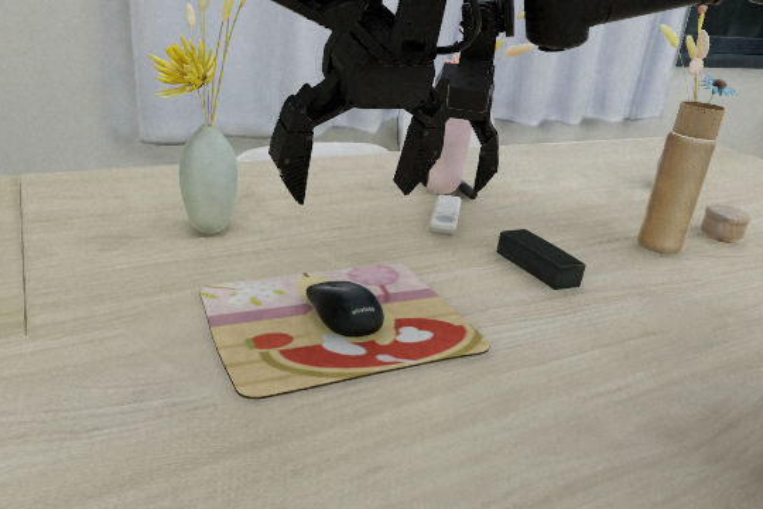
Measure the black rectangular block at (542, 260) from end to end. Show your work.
Actual size ≈ 12.4 cm
Opposite edges: (500, 235), (580, 283)
Size in the image = √((580 - 500)² + (283 - 235)²) = 93 px
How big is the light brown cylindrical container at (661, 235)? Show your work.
Actual size ≈ 21.7 cm
Opposite edges: (655, 251), (703, 102)
Size in the image = √((703 - 655)² + (251 - 102)²) = 157 px
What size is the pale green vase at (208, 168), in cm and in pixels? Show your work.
Actual size ≈ 13.8 cm
Opposite edges: (208, 126), (208, 233)
Size in the image = 233 - 126 = 107 px
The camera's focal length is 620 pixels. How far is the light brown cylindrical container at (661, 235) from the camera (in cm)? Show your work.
Distance from the camera = focal length × actual size / size in the image = 620 × 21.7 / 157 = 85.7 cm
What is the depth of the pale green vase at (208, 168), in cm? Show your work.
Distance from the camera = focal length × actual size / size in the image = 620 × 13.8 / 107 = 80.0 cm
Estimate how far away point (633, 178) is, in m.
1.25
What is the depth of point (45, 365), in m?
0.53
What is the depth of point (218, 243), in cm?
78.7
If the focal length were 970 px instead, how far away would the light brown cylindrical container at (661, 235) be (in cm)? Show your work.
Distance from the camera = focal length × actual size / size in the image = 970 × 21.7 / 157 = 134.1 cm
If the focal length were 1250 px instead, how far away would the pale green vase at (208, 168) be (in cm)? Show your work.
Distance from the camera = focal length × actual size / size in the image = 1250 × 13.8 / 107 = 161.2 cm
